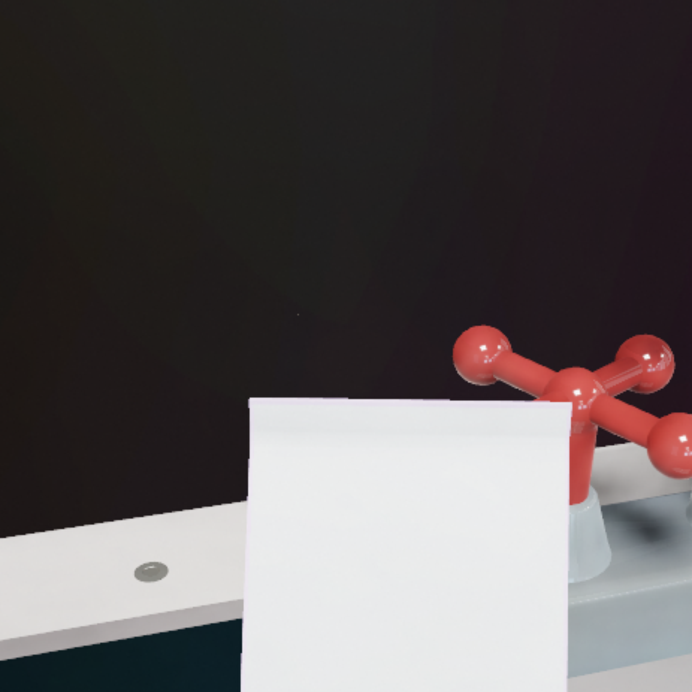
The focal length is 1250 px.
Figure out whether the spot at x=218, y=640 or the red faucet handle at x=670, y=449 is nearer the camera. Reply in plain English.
Of the spot at x=218, y=640 and the red faucet handle at x=670, y=449, the one nearer the lens is the red faucet handle at x=670, y=449.
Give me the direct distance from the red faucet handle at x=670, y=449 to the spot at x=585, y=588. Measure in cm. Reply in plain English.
The real-world distance between the red faucet handle at x=670, y=449 and the spot at x=585, y=588 is approximately 4.1 centimeters.
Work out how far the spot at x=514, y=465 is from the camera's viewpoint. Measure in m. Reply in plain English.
The z-distance from the camera to the spot at x=514, y=465 is 0.143 meters.
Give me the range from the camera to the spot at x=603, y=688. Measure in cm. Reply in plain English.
The spot at x=603, y=688 sits 25.4 centimeters from the camera.
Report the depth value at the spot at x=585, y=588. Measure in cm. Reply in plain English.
The camera is separated from the spot at x=585, y=588 by 25.1 centimeters.
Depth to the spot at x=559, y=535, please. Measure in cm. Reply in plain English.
The camera sees the spot at x=559, y=535 at a depth of 14.1 centimeters.
